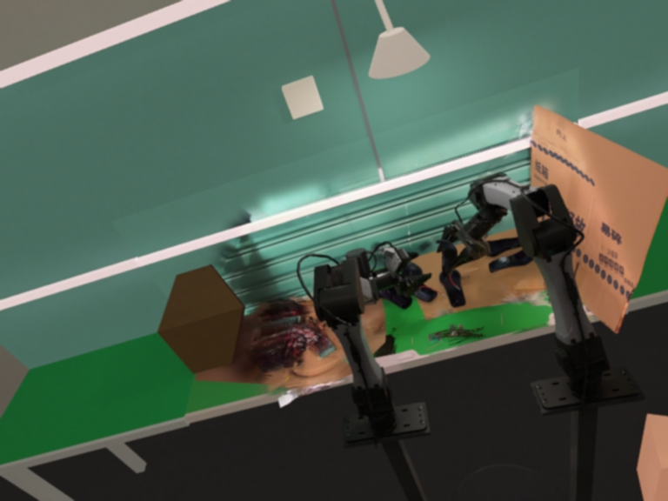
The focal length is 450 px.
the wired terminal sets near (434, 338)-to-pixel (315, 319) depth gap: 21 centimeters
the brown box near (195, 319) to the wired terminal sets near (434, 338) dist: 68 centimeters
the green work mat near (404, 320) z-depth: 133 centimeters
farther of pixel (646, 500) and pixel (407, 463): pixel (646, 500)
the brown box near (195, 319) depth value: 128 centimeters
